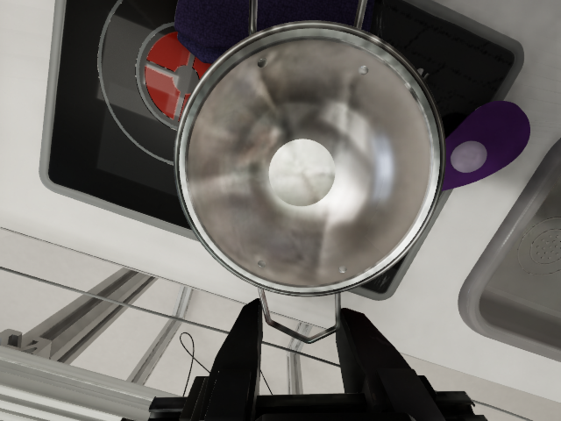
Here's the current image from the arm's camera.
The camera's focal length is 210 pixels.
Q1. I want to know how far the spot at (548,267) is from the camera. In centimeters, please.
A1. ~22.4 cm.

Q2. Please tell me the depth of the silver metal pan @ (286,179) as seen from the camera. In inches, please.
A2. ~4.1 in.

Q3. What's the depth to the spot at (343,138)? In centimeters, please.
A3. ~9.8 cm.

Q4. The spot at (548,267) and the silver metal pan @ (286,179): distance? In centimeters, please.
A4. ~31.8 cm.

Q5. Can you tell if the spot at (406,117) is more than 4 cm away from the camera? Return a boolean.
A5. True

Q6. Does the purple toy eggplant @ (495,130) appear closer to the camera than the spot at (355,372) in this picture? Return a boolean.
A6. False

